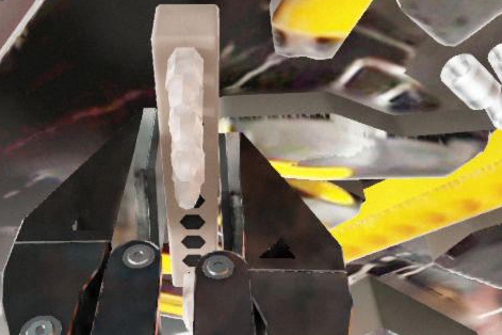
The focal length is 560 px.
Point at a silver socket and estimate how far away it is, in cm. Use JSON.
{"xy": [462, 83], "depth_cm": 18.3}
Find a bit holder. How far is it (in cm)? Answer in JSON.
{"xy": [176, 51], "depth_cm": 9.9}
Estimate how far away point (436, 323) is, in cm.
28.8
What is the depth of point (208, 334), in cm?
7.0
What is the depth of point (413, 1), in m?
0.162
